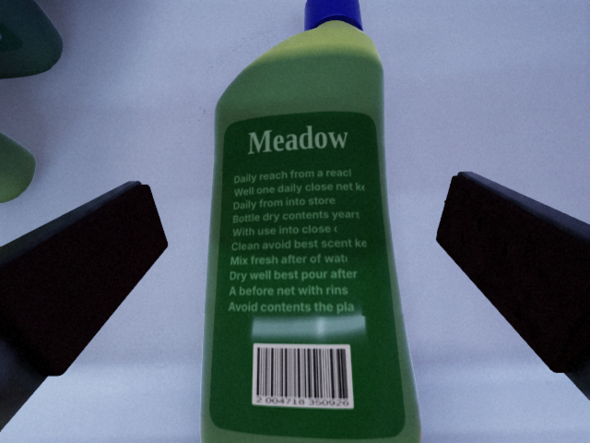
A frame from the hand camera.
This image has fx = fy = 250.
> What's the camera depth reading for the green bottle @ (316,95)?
approximately 103 mm
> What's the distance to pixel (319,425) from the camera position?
approximately 77 mm
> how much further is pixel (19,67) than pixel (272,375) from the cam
approximately 87 mm
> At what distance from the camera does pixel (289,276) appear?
approximately 89 mm
